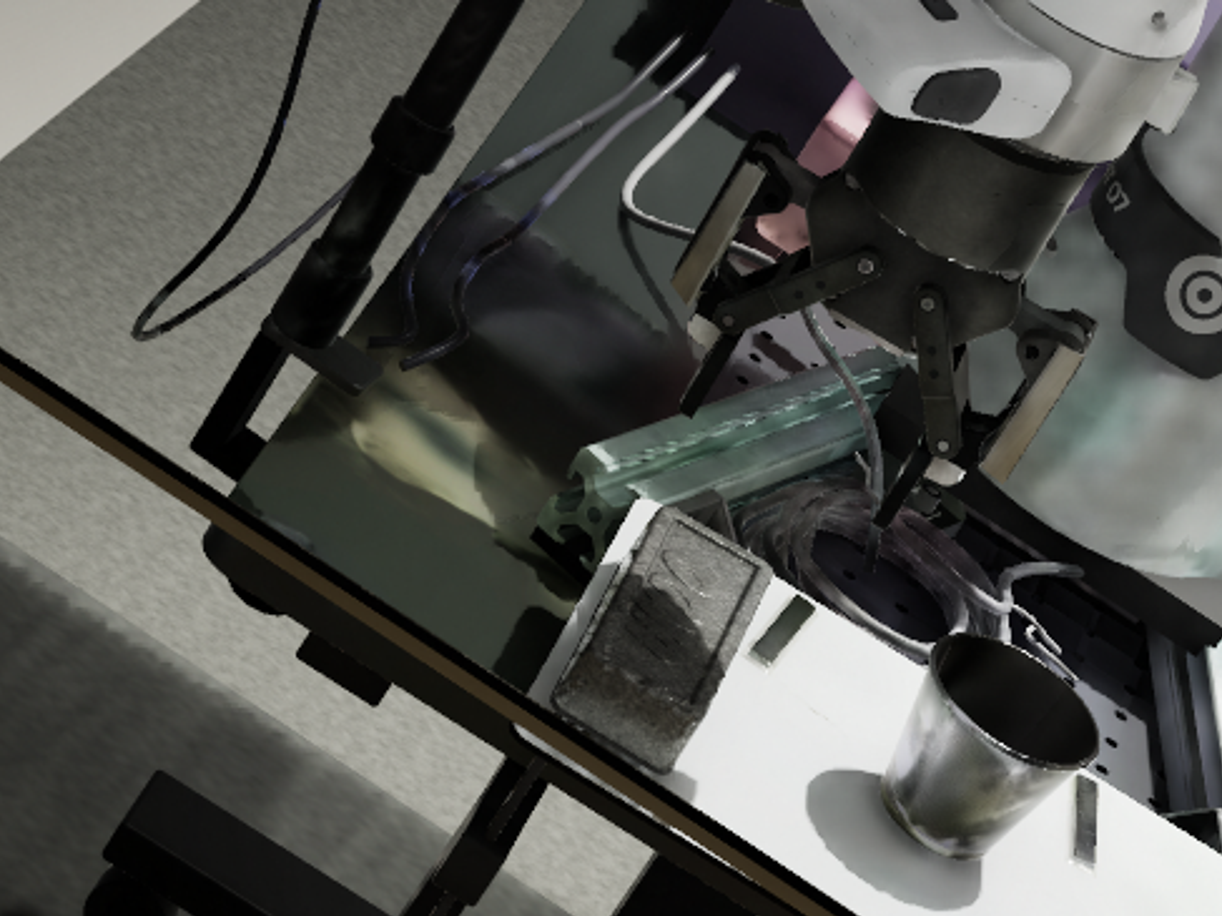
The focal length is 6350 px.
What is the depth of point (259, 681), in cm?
386.0
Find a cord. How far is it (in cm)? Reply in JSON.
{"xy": [467, 274], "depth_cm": 261.3}
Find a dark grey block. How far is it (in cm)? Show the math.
Position in the image: (668, 618)
Edge pixels: (597, 605), (724, 672)
Size in pixels = √((724 - 597)² + (672 - 605)²) = 144 px
Physical size ≈ 5.4 cm
Depth = focal length · physical size / size in pixels = 6350 · 5.4 / 144 = 238.1 cm
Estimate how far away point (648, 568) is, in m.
2.344
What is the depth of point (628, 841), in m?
3.930
